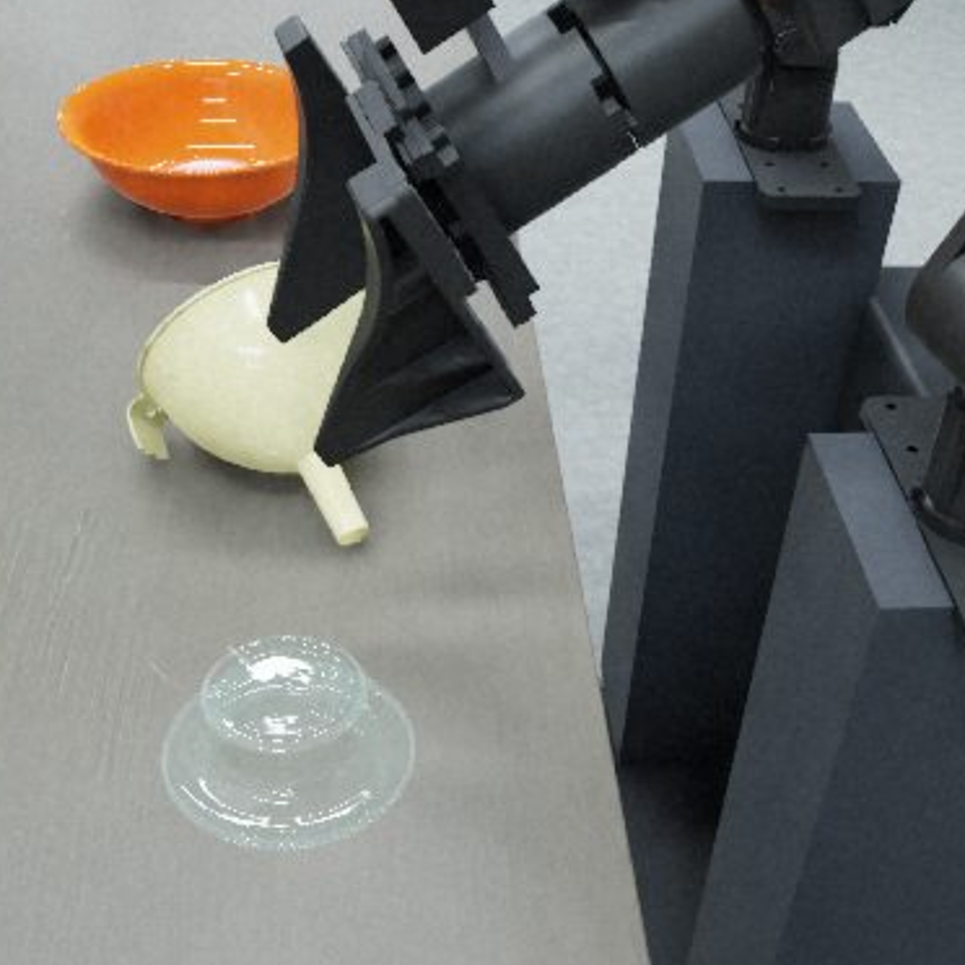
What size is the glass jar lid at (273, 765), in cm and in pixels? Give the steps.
True size ≈ 8.0 cm
Edge pixels: (210, 834), (362, 671)
Apparent size = √((362 - 210)² + (834 - 671)²) = 223 px
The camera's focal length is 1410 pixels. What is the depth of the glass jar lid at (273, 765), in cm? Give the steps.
Distance from the camera = focal length × true size / apparent size = 1410 × 8.0 / 223 = 50.6 cm
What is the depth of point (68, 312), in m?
0.796
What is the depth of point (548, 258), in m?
2.425
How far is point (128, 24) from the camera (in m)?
1.128
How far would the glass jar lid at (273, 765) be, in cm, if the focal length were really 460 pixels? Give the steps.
Distance from the camera = focal length × true size / apparent size = 460 × 8.0 / 223 = 16.5 cm
